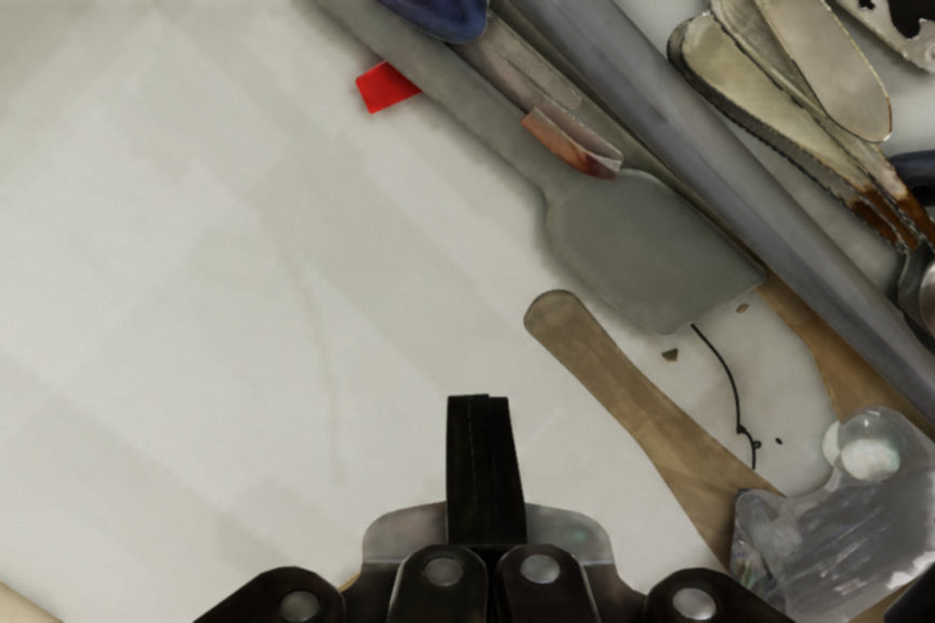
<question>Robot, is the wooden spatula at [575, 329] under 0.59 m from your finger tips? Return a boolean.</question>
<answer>True</answer>
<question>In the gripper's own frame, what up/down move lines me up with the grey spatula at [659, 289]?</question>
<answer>Down by 0.104 m</answer>
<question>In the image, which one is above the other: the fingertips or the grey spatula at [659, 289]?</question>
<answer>The grey spatula at [659, 289]</answer>
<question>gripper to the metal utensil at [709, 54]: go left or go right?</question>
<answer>Right</answer>
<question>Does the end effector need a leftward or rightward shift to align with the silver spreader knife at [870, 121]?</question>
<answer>Right</answer>
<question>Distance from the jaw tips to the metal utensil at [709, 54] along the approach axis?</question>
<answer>0.243 m</answer>
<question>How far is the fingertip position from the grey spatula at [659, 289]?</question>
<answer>0.279 m</answer>
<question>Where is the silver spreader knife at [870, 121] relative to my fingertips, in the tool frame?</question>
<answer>Right by 0.152 m, down by 0.021 m and forward by 0.219 m</answer>
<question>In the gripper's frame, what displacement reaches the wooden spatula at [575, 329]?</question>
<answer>Right by 0.056 m, down by 0.131 m and forward by 0.253 m</answer>
